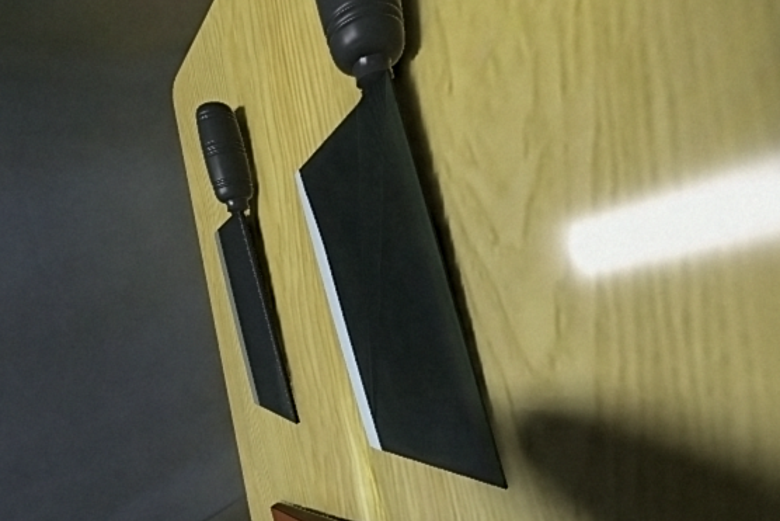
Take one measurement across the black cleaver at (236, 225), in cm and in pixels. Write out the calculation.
True size ≈ 27.0 cm
Edges: (211, 101), (274, 412)
Size in the image = √((274 - 211)² + (412 - 101)²) = 317 px
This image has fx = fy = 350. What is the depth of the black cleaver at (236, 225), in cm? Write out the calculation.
Depth = focal length · true size / size in the image = 350 · 27.0 / 317 = 29.8 cm
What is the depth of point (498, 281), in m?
0.153
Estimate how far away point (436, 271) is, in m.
0.163
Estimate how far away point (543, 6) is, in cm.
12.7
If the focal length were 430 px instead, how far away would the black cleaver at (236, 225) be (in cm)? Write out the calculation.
Depth = focal length · true size / size in the image = 430 · 27.0 / 317 = 36.6 cm
